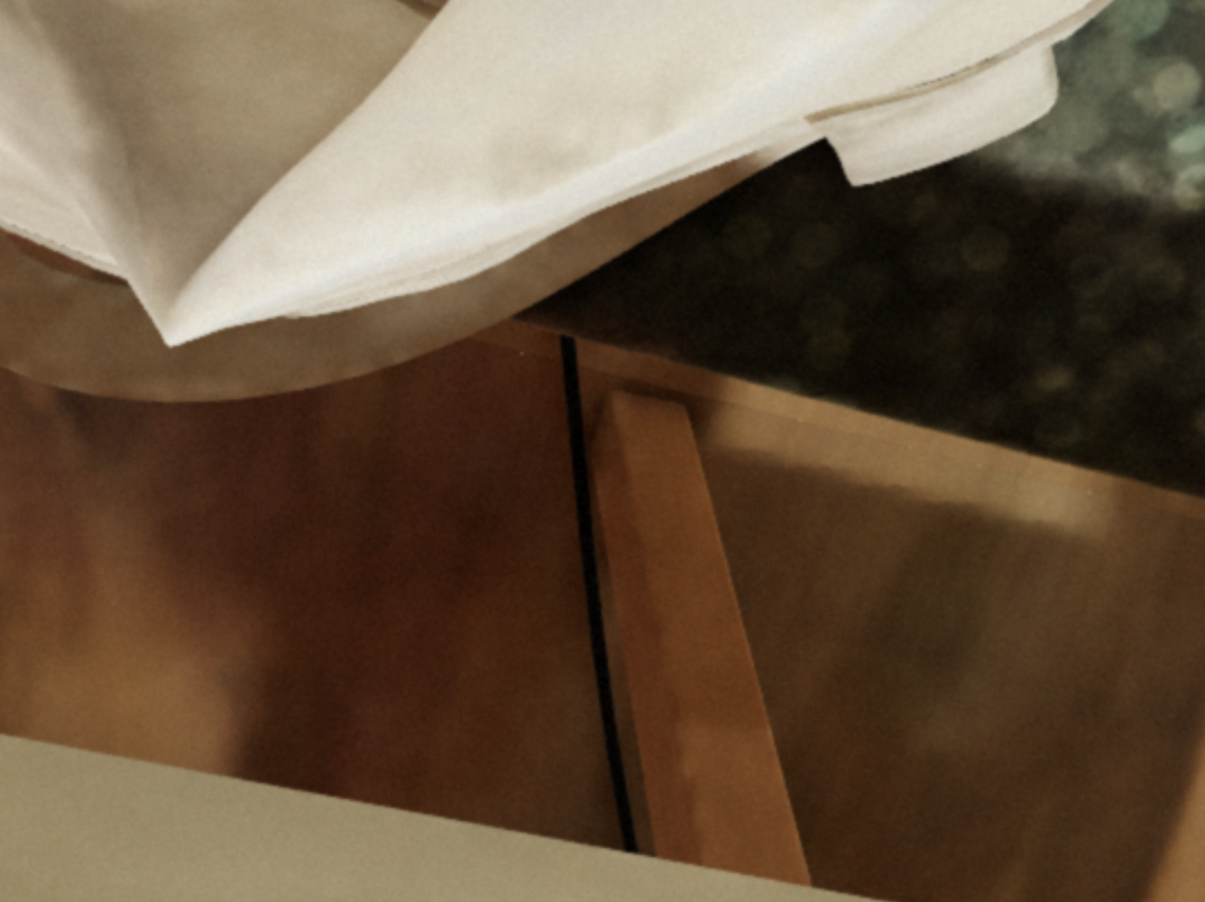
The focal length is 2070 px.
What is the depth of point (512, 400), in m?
1.014
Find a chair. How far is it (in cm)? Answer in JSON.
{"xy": [725, 786], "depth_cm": 73.2}
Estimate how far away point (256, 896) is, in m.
0.289
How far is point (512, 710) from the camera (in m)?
1.097
